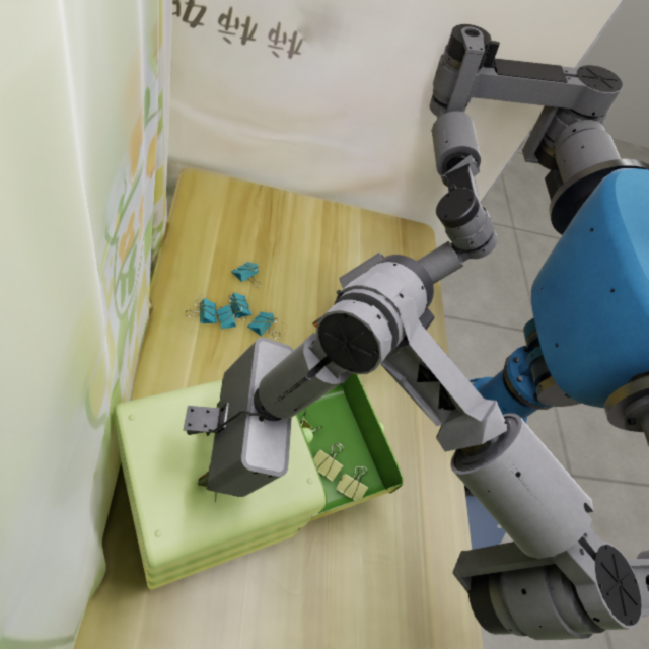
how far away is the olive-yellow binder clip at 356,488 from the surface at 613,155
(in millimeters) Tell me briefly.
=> About 679mm, straight-line.
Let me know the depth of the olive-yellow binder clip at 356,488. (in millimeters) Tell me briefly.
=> Approximately 787mm.
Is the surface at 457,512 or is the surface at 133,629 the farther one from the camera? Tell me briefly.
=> Probably the surface at 457,512.
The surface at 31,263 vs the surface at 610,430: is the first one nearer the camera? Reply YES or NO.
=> YES.
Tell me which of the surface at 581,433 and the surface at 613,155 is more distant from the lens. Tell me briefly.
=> The surface at 581,433, by depth.
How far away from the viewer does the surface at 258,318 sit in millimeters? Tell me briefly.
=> Roughly 1003mm from the viewpoint.
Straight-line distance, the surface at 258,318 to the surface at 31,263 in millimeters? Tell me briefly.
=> It's about 758mm.
